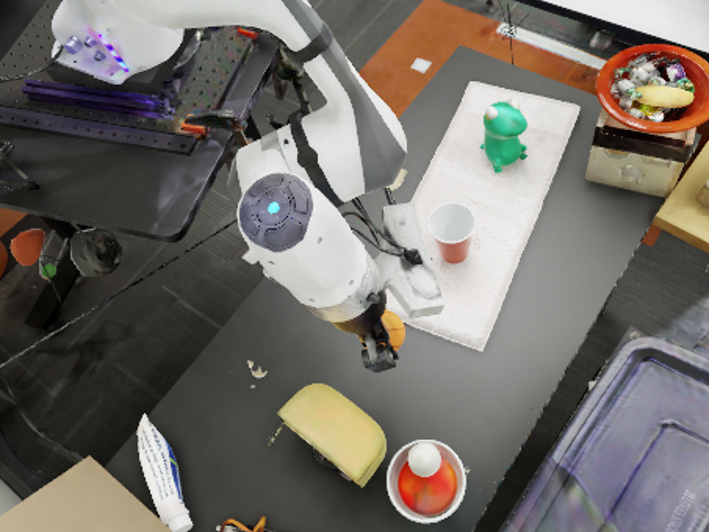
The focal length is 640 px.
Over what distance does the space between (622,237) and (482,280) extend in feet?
0.783

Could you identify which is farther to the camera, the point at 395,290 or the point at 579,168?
the point at 579,168

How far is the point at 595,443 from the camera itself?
76.8cm

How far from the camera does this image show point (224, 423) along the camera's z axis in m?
0.993

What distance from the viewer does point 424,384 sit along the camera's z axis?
3.168 feet

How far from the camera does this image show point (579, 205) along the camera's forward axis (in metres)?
1.064

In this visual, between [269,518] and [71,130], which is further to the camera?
[71,130]

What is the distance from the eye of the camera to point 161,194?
996 mm

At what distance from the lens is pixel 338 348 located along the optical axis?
1018 millimetres

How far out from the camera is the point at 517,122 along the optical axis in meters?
1.025

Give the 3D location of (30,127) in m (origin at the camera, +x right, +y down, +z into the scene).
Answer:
(-0.541, -0.233, 1.100)

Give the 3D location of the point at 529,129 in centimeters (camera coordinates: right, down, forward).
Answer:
(32.0, -25.0, 115.2)

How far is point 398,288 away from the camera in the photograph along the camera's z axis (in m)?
0.679

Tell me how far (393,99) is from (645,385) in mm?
1658

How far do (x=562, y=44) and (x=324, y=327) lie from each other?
1.685 m

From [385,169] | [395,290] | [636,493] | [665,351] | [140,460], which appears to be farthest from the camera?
[140,460]

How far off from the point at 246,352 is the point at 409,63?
159.2cm

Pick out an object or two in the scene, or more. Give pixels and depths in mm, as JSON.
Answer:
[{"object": "dark purple-grey plastic lid", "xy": [687, 432], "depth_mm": 738}, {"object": "red bowl", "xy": [700, 113], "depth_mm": 895}, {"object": "yellow sponge", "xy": [332, 412], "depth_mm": 889}]
